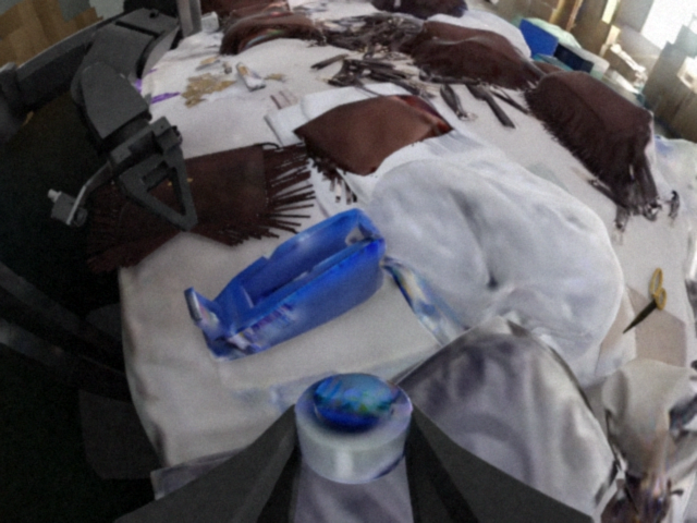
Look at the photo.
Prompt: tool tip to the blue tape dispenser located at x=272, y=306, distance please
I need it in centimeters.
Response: ~20 cm

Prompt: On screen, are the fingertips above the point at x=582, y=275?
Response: no

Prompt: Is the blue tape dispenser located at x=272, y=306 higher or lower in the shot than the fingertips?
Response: higher

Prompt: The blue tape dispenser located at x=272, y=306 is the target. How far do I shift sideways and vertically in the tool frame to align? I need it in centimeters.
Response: 8 cm left, then 4 cm down

